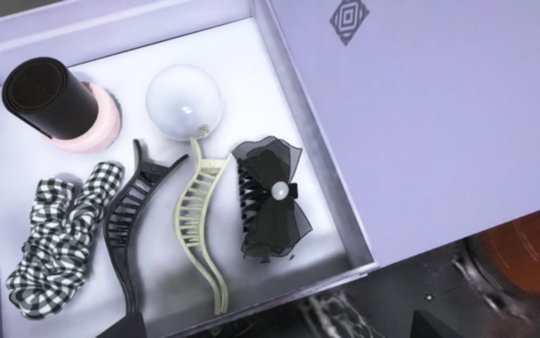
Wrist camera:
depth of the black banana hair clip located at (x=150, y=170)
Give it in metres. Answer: 0.233 metres
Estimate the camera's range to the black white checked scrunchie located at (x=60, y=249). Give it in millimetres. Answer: 213 millimetres
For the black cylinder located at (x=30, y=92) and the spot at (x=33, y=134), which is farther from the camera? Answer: The spot at (x=33, y=134)
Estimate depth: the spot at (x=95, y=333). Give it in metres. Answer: 0.220 metres
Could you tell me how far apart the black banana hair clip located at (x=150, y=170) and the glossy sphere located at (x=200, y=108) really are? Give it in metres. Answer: 0.051 metres
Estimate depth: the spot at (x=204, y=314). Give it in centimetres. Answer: 22.1 centimetres
